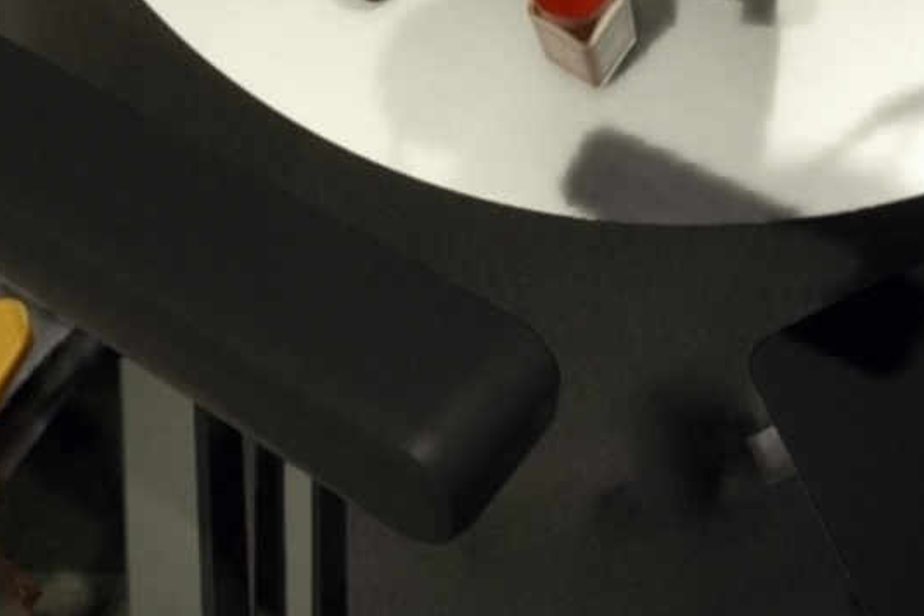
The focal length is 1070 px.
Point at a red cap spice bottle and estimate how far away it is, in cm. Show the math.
Position in the image: (582, 45)
Opposite edges: (541, 49), (632, 24)
Size in the image = √((632 - 541)² + (49 - 24)²) = 94 px
Physical size ≈ 5.5 cm
Depth = focal length · physical size / size in the image = 1070 · 5.5 / 94 = 62.6 cm
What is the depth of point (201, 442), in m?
0.259
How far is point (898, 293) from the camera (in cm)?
53.3
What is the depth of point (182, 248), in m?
0.184
